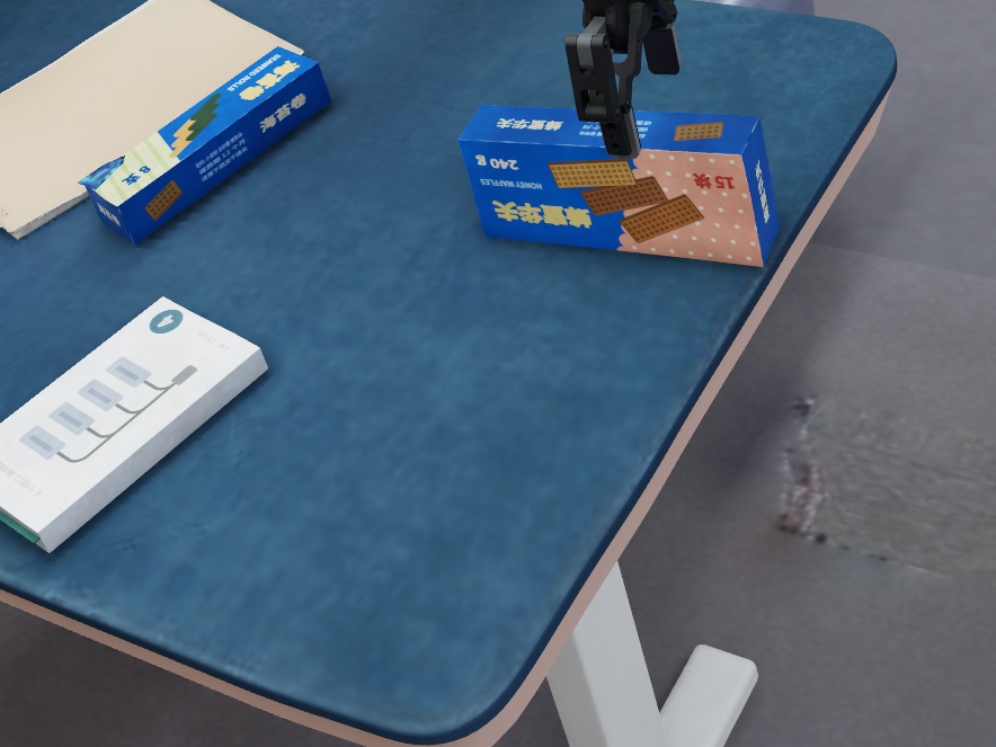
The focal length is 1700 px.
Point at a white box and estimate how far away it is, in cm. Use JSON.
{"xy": [109, 408], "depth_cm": 114.5}
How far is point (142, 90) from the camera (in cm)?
149.5
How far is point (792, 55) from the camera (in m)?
1.342
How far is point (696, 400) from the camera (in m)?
1.081
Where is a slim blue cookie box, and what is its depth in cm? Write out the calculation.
Pixel: (218, 129)
Endpoints: (99, 218), (319, 67)
Span in the image = √((319 − 99)² + (218 − 67)²) = 267 px
Real span ≈ 21.7 cm
Distance from the camera = focal length × real span ÷ span in the image = 1700 × 21.7 ÷ 267 = 138.2 cm
